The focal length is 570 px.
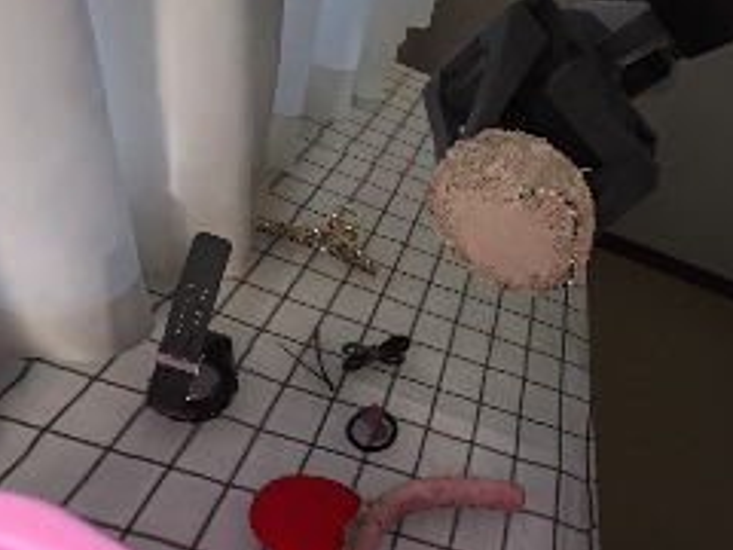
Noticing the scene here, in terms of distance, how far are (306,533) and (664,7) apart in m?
0.33

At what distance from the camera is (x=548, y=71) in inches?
11.07

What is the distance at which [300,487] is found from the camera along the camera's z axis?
1.196ft

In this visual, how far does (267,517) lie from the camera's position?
35.2cm

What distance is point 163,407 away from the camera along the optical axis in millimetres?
412

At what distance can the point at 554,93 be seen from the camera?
0.26 metres

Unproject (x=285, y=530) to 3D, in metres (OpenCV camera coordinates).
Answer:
(-0.042, 0.152, 0.346)

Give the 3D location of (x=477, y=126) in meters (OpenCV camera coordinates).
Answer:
(0.048, -0.059, 0.231)

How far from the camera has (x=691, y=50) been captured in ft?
0.79

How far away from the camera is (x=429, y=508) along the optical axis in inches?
15.47

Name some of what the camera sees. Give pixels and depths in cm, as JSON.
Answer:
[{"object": "pink headband", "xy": [316, 511], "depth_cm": 35.1}, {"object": "black wristwatch", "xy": [181, 392], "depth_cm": 40.2}, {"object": "dark bow hair accessory", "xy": [392, 343], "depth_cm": 51.9}]

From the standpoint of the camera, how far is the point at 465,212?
230 mm
